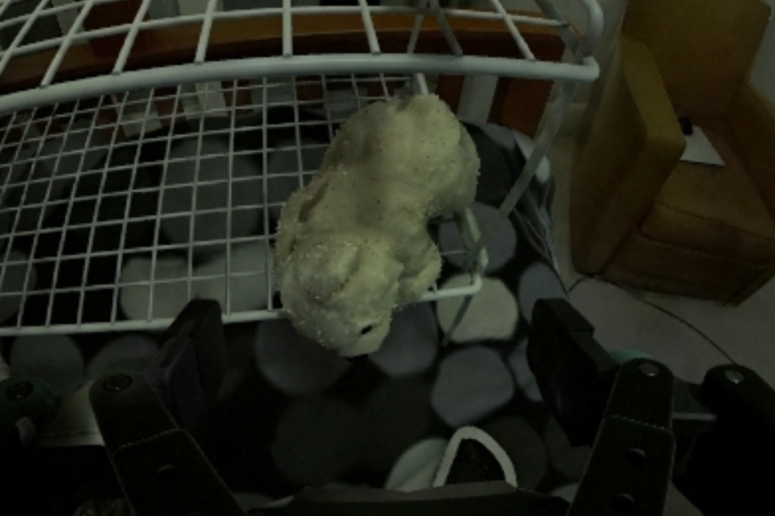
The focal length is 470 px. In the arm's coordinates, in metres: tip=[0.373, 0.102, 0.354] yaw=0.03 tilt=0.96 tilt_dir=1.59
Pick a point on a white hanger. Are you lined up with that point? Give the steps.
White hanger: at (445, 461)
Where the gripper would land if lowered vertically: (354, 471)
Error right in the image ≈ 0.076 m
Error up in the image ≈ 0.005 m
Image right, in the arm's axes = (cos(yaw), sin(yaw)) = (cos(0.03), sin(0.03)) = (1.000, 0.030)
Image up, in the arm's axes = (-sin(yaw), cos(yaw)) = (-0.030, 1.000)
Move = error right × image right + error up × image up = 0.076 × (1.000, 0.030) + 0.005 × (-0.030, 1.000) = (0.076, 0.007) m
Goal = tip + move = (0.373, 0.102) + (0.076, 0.007) = (0.449, 0.109) m
Length of the move = √(0.076² + 0.007²) = 0.076 m
Lined up (within 0.02 m)? 0.076 ≥ 0.02, so no
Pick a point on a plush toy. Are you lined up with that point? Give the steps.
Plush toy: at (424, 151)
Where the gripper would land if lowered vertically: (354, 471)
Error right in the image ≈ 0.035 m
Error up in the image ≈ 0.134 m
Image right, in the arm's axes = (cos(yaw), sin(yaw)) = (cos(0.03), sin(0.03)) = (1.000, 0.030)
Image up, in the arm's axes = (-sin(yaw), cos(yaw)) = (-0.030, 1.000)
Move = error right × image right + error up × image up = 0.035 × (1.000, 0.030) + 0.134 × (-0.030, 1.000) = (0.031, 0.135) m
Goal = tip + move = (0.373, 0.102) + (0.031, 0.135) = (0.404, 0.237) m
Length of the move = √(0.031² + 0.135²) = 0.139 m
Lined up (within 0.02 m)? 0.139 ≥ 0.02, so no
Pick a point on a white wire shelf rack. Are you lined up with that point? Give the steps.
White wire shelf rack: at (228, 232)
Where the gripper would land if lowered vertically: (354, 471)
Error right in the image ≈ -0.090 m
Error up in the image ≈ 0.134 m
Image right, in the arm's axes = (cos(yaw), sin(yaw)) = (cos(0.03), sin(0.03)) = (1.000, 0.030)
Image up, in the arm's axes = (-sin(yaw), cos(yaw)) = (-0.030, 1.000)
Move = error right × image right + error up × image up = -0.090 × (1.000, 0.030) + 0.134 × (-0.030, 1.000) = (-0.094, 0.131) m
Goal = tip + move = (0.373, 0.102) + (-0.094, 0.131) = (0.279, 0.233) m
Length of the move = √((-0.094)² + 0.131²) = 0.161 m
Lined up (within 0.02 m)? 0.161 ≥ 0.02, so no
